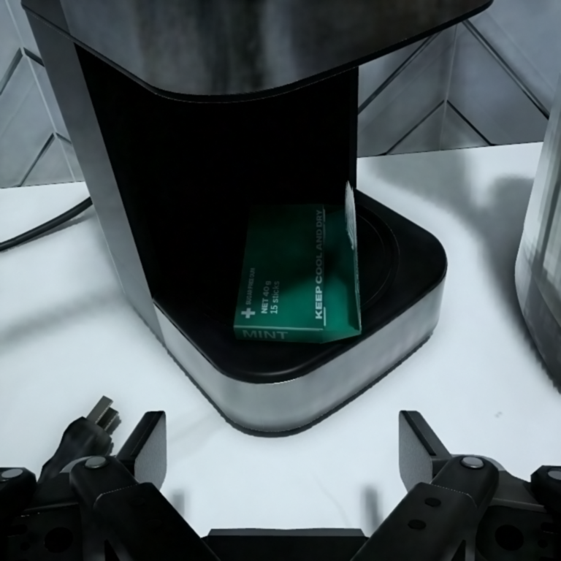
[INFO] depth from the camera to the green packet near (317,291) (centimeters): 25.4
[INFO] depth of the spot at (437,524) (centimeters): 9.7
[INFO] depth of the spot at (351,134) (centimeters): 30.7
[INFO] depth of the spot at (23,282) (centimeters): 36.4
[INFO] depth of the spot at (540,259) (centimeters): 27.5
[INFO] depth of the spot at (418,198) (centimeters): 40.1
